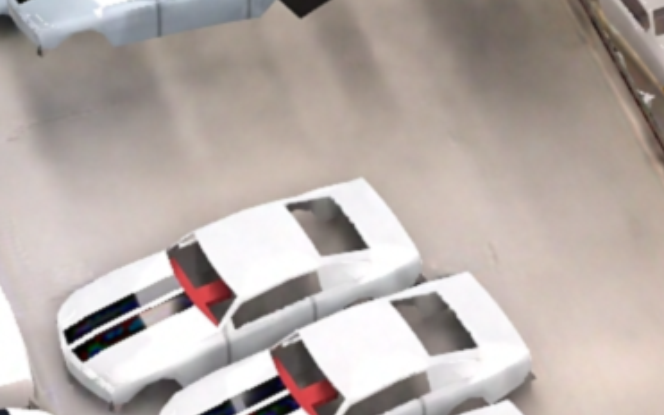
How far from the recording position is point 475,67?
4.208ft

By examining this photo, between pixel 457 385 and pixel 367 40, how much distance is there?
197 millimetres

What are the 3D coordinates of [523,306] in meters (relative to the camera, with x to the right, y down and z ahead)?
(0.070, 0.036, 1.197)

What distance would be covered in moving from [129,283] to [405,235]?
0.102 m

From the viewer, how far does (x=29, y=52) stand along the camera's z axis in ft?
4.231

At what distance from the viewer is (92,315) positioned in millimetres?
1170

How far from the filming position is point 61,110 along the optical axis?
126.8 cm

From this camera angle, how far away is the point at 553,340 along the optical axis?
3.891 ft

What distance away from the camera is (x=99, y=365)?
1157 mm

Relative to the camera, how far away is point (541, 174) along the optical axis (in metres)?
1.243

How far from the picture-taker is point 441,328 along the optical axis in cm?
119.0

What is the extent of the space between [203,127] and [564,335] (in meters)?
0.170

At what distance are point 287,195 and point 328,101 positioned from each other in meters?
0.053

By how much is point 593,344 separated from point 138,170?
0.189m

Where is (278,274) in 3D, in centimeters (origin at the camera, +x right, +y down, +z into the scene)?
(-1.9, 2.4, 116.7)

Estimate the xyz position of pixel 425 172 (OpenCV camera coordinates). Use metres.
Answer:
(0.035, -0.013, 1.244)

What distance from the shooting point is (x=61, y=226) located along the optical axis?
1.226 metres

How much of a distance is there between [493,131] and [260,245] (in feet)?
0.422
